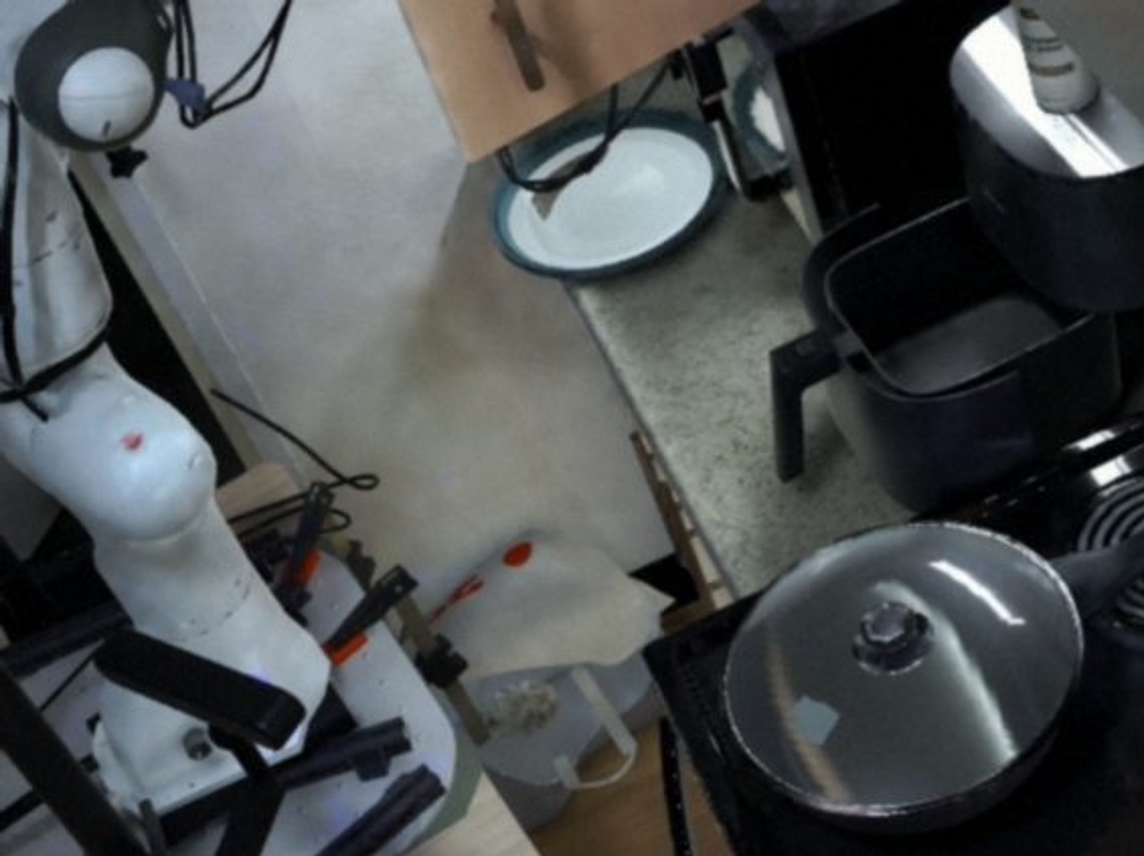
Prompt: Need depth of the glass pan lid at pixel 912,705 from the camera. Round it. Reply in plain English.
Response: The depth of the glass pan lid at pixel 912,705 is 1.6 m.

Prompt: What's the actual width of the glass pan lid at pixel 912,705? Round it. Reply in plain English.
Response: Edge to edge, the glass pan lid at pixel 912,705 spans about 0.3 m.

